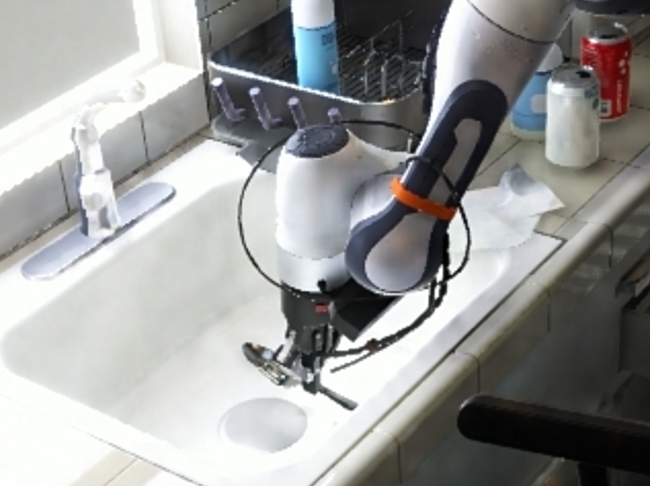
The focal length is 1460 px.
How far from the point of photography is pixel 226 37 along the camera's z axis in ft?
6.670

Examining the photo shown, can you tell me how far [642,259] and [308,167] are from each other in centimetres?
53.6

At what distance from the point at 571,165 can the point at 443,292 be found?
0.377 metres

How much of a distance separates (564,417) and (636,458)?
5.0 centimetres

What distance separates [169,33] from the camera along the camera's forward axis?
201.8 centimetres

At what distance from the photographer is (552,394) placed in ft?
5.736

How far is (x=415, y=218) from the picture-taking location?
148.4 centimetres

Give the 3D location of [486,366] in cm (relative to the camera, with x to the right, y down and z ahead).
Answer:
(17.2, 13.1, 155.4)

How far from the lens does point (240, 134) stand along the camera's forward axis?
1976mm

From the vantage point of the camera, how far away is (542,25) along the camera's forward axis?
1.420 meters

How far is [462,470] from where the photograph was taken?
1596 mm

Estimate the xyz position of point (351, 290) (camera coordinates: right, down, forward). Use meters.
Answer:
(0.030, 0.053, 1.635)

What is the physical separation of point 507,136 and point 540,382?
395 millimetres

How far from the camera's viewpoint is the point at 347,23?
7.001 ft
